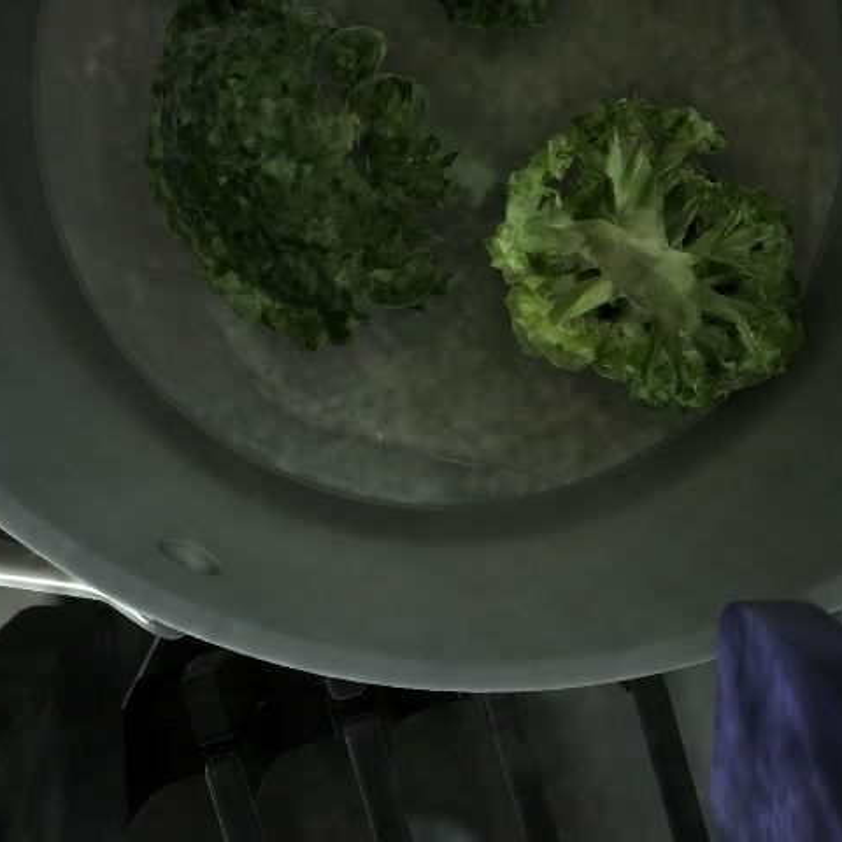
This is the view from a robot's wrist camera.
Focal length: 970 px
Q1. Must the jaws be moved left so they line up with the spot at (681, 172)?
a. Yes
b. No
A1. b. No

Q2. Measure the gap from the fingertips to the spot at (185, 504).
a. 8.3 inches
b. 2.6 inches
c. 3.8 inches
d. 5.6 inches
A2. c. 3.8 inches

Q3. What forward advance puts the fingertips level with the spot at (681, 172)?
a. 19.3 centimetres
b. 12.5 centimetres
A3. b. 12.5 centimetres

